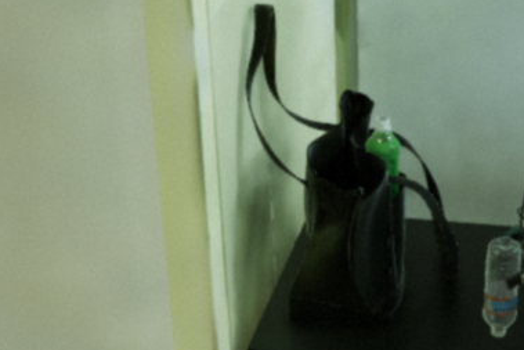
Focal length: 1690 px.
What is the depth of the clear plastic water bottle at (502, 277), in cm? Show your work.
Real size ≈ 19.6 cm
Endpoints: (498, 337), (505, 236)
Size in the image = sqrt((505 - 498)^2 + (337 - 236)^2) = 101 px
Depth = focal length * real size / size in the image = 1690 * 19.6 / 101 = 328.0 cm
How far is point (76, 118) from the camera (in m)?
2.886
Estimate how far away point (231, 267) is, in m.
3.104
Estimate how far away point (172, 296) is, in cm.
289.2
